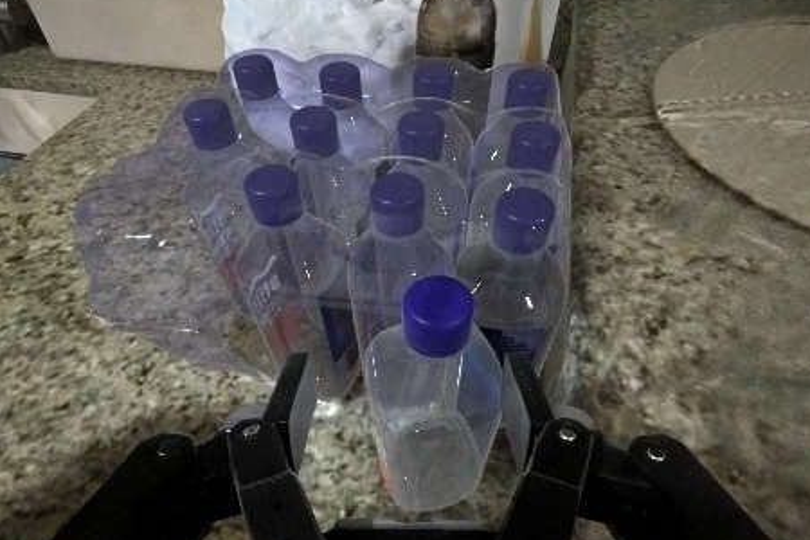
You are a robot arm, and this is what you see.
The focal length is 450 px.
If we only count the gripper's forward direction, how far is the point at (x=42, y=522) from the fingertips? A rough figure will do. 7 centimeters
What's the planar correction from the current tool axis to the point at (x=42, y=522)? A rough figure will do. left by 24 centimeters / down by 17 centimeters
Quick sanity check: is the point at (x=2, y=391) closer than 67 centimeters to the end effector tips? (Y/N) Y
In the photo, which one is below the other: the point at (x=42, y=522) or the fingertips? the point at (x=42, y=522)
